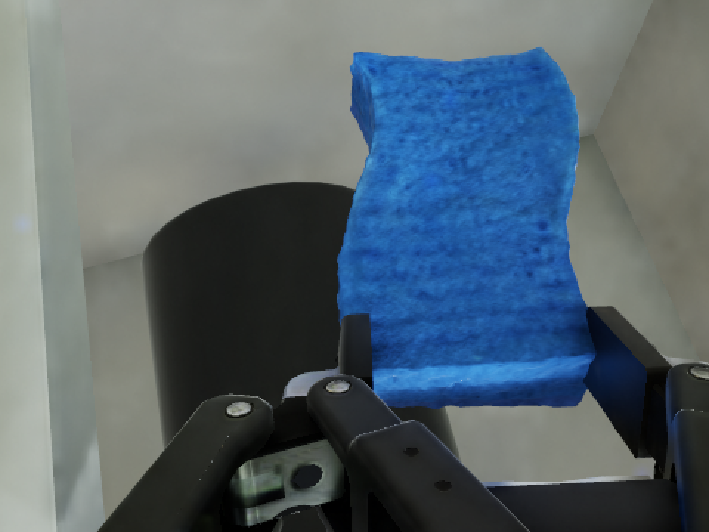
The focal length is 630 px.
measured depth of the blue sponge seen at <477, 135> ... 196 millimetres
the spot at pixel <420, 290> distance from lens ... 170 millimetres
nearest pick (the spot at pixel <195, 342>, the spot at pixel <684, 515>) ... the spot at pixel <684, 515>
lens-to-spot at pixel <508, 312> distance ... 165 millimetres
camera depth of the spot at pixel <505, 485> ... 96 millimetres
